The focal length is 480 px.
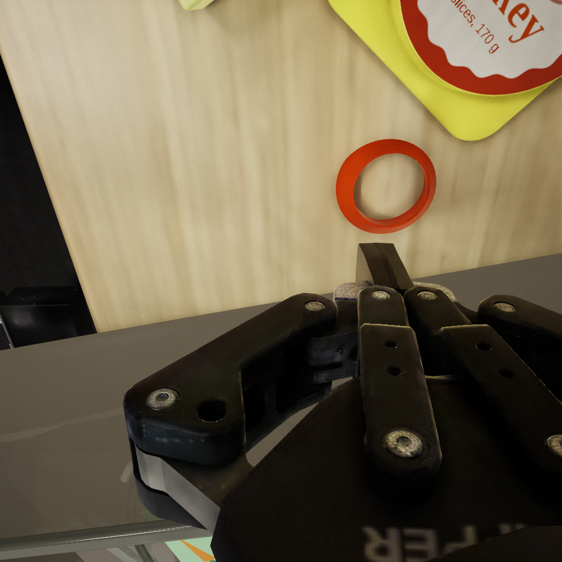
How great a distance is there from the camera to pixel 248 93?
0.623ft

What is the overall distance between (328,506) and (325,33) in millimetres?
165

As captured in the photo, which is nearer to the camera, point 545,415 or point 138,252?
point 545,415

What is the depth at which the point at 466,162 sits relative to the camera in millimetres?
204

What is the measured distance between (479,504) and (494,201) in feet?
0.562

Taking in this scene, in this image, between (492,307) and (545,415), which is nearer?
(545,415)

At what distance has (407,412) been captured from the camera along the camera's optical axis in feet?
0.264

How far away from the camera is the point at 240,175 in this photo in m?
0.209

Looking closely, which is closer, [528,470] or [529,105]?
[528,470]

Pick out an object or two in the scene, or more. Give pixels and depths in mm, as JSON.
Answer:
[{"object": "orange red ring", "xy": [387, 225], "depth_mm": 213}]

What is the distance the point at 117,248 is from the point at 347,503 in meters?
0.189

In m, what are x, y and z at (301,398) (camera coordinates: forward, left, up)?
(0.124, -0.005, -0.031)

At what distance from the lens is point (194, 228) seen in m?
0.224

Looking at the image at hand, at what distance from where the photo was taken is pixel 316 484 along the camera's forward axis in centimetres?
7.5

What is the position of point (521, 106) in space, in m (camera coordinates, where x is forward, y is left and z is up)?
(0.186, -0.094, 0.068)

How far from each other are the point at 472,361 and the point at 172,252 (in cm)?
16.7

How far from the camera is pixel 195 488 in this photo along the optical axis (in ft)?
0.271

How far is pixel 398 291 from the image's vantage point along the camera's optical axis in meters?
0.135
